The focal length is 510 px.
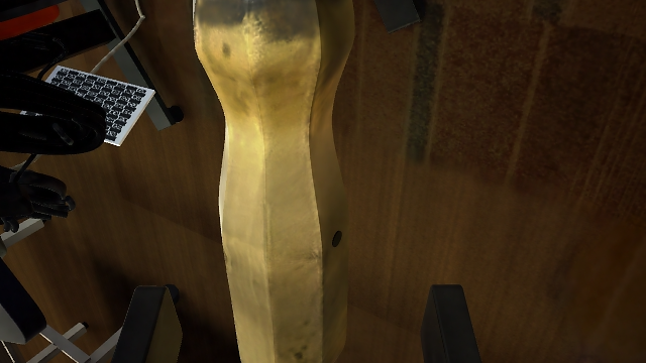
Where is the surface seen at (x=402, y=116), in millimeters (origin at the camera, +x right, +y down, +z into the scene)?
(165, -136, 1065)

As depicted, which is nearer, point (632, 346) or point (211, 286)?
point (632, 346)

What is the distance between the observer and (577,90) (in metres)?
0.859

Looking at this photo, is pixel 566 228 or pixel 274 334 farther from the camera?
pixel 566 228

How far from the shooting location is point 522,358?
1.233m

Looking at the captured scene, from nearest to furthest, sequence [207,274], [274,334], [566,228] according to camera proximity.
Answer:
1. [274,334]
2. [566,228]
3. [207,274]

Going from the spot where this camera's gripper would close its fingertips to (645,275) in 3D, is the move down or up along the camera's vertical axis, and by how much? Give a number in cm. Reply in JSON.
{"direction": "down", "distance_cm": 14.9}

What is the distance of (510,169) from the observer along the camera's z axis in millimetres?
998

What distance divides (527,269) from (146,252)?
4.688 feet

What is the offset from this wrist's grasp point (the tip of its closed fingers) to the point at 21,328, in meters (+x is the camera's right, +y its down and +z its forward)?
(-0.176, 0.060, 0.179)

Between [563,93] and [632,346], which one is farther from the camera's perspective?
[632,346]

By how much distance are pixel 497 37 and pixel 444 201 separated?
0.375 meters

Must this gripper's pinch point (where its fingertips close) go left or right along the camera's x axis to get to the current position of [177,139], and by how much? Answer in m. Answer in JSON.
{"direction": "left", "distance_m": 0.426}

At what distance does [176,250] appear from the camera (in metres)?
1.851

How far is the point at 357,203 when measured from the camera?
125.8 cm

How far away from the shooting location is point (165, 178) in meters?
1.652

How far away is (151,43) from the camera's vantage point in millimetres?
1357

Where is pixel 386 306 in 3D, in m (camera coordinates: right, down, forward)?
(0.172, 0.341, 1.398)

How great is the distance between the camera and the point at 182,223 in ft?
5.691

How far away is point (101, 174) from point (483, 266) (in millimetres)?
1381

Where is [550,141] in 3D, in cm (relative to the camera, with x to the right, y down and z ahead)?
(41.3, -7.2, 92.8)

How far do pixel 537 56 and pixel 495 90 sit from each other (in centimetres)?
9.5

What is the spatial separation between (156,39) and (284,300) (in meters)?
1.338

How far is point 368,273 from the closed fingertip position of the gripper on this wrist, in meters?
1.264

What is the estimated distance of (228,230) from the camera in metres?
0.129

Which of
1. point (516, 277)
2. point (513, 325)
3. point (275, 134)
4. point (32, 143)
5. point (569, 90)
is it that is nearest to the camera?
point (275, 134)

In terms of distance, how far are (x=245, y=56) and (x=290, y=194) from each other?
0.036m
